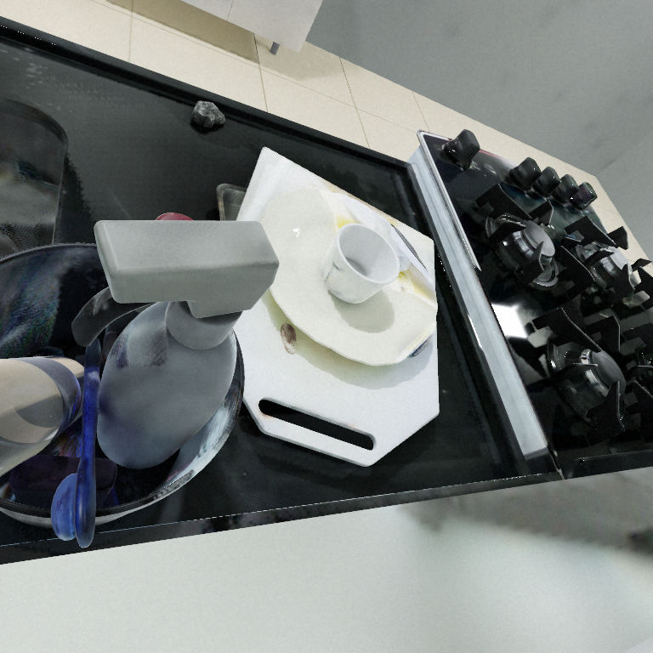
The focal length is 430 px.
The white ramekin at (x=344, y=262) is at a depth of 441 mm.
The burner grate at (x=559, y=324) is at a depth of 599 mm.
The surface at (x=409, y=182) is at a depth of 748 mm.
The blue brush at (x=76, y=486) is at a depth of 199 mm.
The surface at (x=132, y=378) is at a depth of 219 mm.
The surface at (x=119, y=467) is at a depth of 327 mm.
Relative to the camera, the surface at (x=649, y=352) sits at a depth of 740 mm.
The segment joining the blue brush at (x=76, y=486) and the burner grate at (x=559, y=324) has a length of 598 mm.
